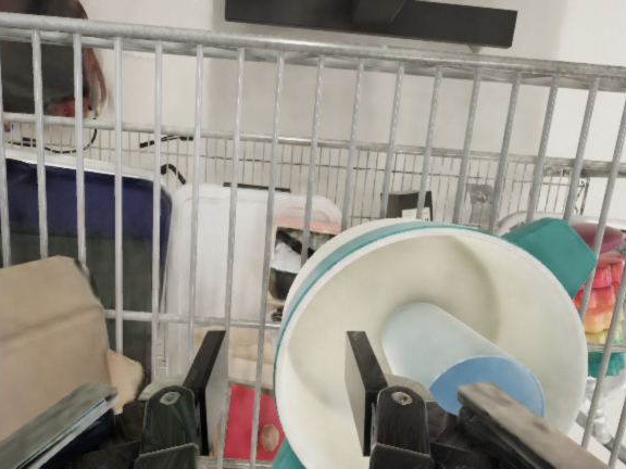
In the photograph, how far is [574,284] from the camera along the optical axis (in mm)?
151

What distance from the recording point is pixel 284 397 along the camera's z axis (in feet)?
0.485

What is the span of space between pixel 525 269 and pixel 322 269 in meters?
0.084

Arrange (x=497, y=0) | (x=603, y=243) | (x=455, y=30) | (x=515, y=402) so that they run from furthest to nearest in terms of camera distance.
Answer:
(x=497, y=0) → (x=455, y=30) → (x=603, y=243) → (x=515, y=402)

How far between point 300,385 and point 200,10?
0.892 meters

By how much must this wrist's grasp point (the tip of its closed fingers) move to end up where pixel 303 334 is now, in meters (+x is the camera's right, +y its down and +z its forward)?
(0.005, 0.010, 0.061)

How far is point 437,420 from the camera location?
9.4 cm

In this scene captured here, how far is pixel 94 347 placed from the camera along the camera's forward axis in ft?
0.605

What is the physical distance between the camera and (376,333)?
20.4 centimetres

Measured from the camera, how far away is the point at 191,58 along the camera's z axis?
32.51 inches

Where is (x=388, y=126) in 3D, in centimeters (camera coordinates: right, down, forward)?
(18.0, -26.2, 89.0)

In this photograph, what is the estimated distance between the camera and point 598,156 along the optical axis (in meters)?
0.945

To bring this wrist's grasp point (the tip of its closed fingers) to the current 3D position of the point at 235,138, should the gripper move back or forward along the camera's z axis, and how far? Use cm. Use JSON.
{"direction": "forward", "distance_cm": 4.3}

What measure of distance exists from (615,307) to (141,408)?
0.820 ft

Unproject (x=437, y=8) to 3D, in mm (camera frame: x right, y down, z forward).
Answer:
(259, -477, 780)

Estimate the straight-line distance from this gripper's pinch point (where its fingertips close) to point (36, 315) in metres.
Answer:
0.118

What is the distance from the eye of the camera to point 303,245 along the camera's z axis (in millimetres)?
195

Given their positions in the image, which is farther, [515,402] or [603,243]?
[603,243]

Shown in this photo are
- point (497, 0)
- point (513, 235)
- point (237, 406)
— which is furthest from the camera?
point (497, 0)

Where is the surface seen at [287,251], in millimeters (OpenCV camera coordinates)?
(-41, 26, 554)

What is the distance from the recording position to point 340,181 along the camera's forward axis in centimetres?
90.5

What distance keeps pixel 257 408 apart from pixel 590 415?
199mm

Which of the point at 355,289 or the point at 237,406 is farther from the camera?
the point at 237,406

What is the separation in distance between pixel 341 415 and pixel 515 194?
912 millimetres

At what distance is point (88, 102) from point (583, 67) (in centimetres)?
92.1

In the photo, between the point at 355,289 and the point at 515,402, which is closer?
the point at 515,402

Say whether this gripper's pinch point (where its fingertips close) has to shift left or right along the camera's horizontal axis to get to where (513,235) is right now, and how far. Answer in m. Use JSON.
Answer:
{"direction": "right", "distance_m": 0.091}
